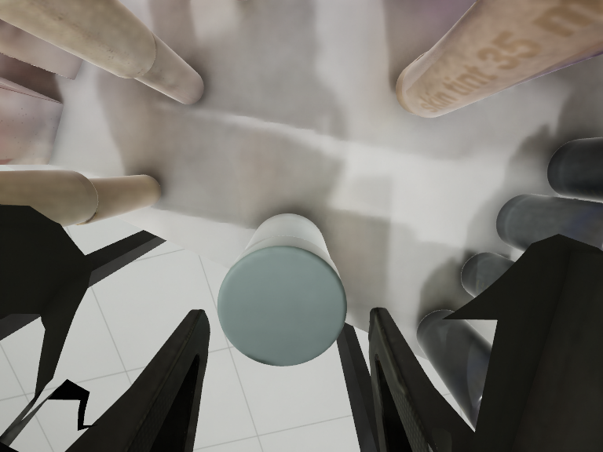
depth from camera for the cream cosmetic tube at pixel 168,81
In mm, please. Approximately 115mm.
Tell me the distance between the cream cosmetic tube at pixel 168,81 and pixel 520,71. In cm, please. 11.4cm
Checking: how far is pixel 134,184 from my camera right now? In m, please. 0.135m from the camera.
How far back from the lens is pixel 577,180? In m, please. Depth: 0.142m.
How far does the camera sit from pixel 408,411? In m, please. Roughly 0.076m from the viewpoint.
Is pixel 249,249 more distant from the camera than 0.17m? No.
